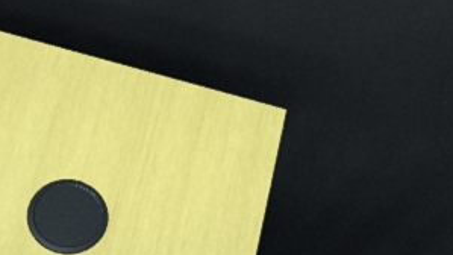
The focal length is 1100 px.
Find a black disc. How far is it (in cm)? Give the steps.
Pixel: (76, 225)
Edge pixels: (27, 217), (109, 217)
Span in the image = 109 - 27 = 82 px
Physical span: about 6.1 cm
Distance = focal length * physical span / span in the image = 1100 * 6.1 / 82 = 81.8 cm
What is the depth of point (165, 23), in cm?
104.0
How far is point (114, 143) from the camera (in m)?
0.871
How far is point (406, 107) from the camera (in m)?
1.130
